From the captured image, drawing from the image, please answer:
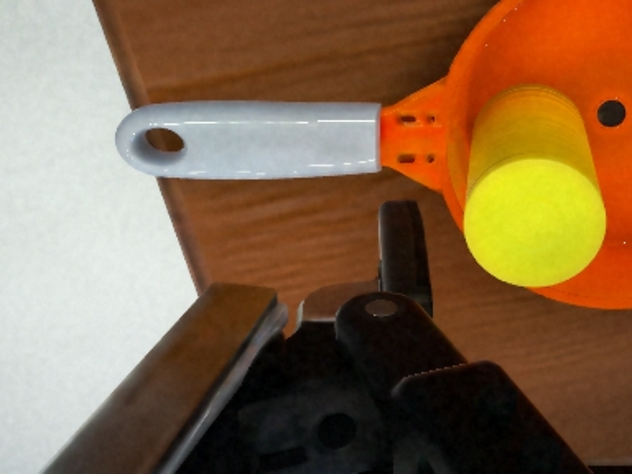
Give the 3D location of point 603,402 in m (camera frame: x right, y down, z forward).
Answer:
(0.088, 0.051, 0.286)

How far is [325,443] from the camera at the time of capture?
0.120 meters

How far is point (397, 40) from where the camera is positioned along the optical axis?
0.804 ft

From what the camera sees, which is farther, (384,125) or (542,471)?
(384,125)

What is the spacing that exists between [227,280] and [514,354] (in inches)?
3.49

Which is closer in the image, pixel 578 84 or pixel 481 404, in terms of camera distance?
pixel 481 404

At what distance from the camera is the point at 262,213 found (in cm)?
26.6

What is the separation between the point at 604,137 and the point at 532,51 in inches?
1.19

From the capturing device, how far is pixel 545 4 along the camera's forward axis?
235 mm

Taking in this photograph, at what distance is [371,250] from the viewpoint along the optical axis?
0.269 meters

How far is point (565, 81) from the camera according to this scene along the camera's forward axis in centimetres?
24.2

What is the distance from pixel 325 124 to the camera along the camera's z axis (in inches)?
8.79

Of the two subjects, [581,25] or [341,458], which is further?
[581,25]

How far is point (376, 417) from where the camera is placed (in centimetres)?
12.2

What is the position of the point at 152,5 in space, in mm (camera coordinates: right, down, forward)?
(-42, -60, 245)

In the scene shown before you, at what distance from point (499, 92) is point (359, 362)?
147mm

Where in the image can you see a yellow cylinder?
[524,209]

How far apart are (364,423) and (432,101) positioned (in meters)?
0.119
